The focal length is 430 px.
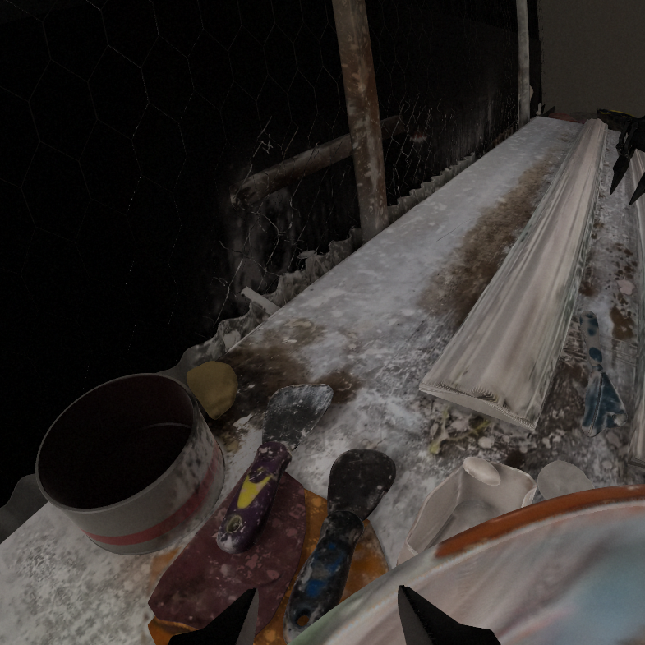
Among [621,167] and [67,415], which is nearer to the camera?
[67,415]

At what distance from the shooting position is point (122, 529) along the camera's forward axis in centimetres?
30.0

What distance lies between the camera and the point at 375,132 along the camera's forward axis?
0.748 meters

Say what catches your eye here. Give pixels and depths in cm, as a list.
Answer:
- black handled putty knife (346, 514): 32.0 cm
- white plaster molding (487, 380): 39.7 cm
- purple handled putty knife (285, 412): 44.0 cm
- tan sponge (211, 382): 45.5 cm
- round grey container (139, 481): 39.4 cm
- blue putty knife (600, 390): 39.7 cm

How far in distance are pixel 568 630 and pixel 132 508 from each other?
0.314 metres

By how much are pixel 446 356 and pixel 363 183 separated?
45.0 cm

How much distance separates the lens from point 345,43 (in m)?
0.639

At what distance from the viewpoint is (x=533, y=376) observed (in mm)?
420

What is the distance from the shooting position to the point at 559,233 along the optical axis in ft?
2.155

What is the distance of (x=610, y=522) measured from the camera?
0.134 metres

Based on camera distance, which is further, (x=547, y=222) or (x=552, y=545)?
(x=547, y=222)

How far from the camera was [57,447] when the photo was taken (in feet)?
1.199

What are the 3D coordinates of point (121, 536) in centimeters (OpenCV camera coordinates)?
(-17.1, 18.1, 30.5)

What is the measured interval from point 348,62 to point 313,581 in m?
0.753

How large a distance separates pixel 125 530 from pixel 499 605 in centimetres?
28.9

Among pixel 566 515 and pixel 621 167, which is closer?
pixel 566 515

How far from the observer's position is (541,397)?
399 millimetres

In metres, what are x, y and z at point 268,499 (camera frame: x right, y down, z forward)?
(-0.046, 0.151, 0.342)
